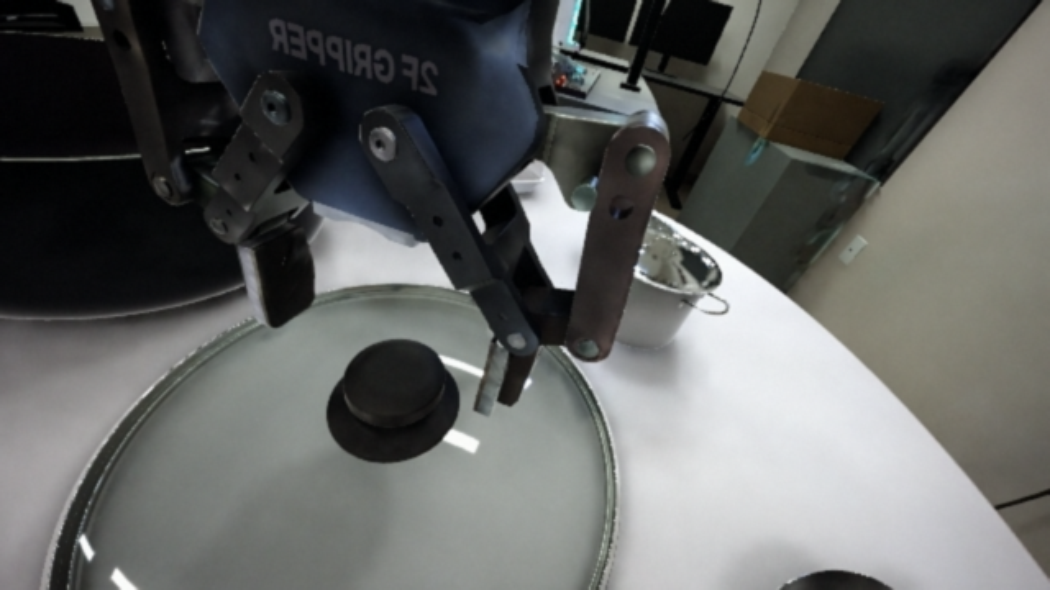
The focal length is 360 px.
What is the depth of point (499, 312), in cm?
9.7
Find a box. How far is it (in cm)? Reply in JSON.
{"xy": [773, 135], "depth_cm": 154.1}
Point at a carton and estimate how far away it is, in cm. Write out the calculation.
Position in the image: (832, 104)
Opposite edges: (749, 92), (867, 124)
Size in pixels = sqrt((867 - 749)^2 + (124 - 92)^2) = 122 px
Physical size: about 53.7 cm
Depth = focal length * physical size / size in pixels = 360 * 53.7 / 122 = 158.5 cm
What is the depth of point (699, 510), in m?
0.202
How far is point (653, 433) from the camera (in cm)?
23.6
